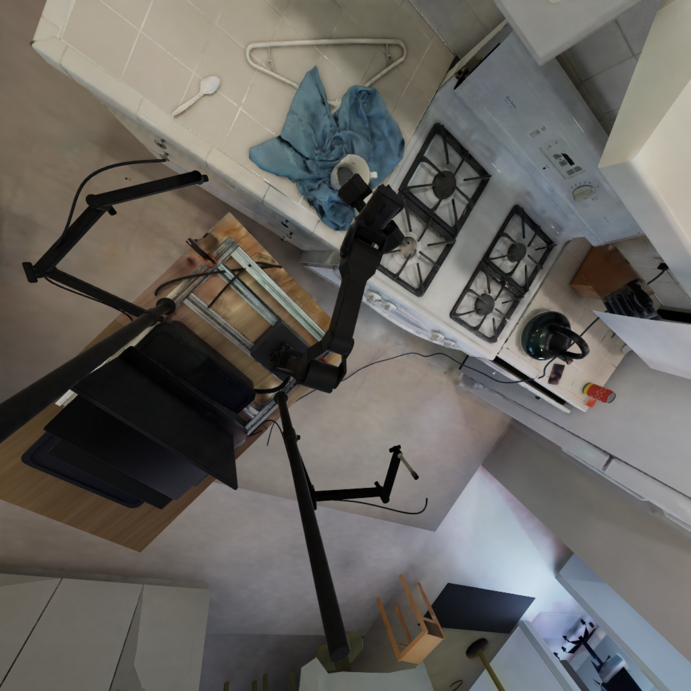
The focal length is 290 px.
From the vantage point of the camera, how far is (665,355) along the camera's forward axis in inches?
41.71

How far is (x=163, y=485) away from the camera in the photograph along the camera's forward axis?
805 millimetres

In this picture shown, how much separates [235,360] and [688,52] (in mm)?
1066

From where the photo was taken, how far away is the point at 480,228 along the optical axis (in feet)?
3.357

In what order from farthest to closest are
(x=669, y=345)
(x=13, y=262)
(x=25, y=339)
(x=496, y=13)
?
(x=25, y=339)
(x=13, y=262)
(x=669, y=345)
(x=496, y=13)

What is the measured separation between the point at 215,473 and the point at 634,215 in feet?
2.592

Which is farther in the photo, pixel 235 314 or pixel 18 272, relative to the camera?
pixel 18 272

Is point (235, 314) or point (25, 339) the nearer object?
point (235, 314)

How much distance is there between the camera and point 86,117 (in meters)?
1.297

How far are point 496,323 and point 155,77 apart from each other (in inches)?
49.92

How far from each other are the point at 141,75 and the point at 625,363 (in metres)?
2.131

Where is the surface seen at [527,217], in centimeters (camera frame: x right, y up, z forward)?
(65.9, 46.3, 106.0)

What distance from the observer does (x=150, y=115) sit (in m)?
0.671

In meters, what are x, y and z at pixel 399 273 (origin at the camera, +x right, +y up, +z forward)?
(0.176, 0.232, 0.945)

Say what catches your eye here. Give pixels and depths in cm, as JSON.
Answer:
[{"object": "white mug", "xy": [360, 167], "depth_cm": 77.3}, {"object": "stove grate", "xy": [408, 204], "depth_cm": 91.6}, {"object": "blue cloth", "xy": [371, 129], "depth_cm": 80.7}, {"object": "knife block", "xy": [601, 262], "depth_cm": 111.9}, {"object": "laptop", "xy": [147, 432], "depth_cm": 51.2}, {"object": "paper sheet", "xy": [665, 353], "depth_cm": 104.4}]

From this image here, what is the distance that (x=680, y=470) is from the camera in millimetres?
1165

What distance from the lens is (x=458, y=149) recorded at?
0.916 m

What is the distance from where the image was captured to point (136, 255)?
1502mm
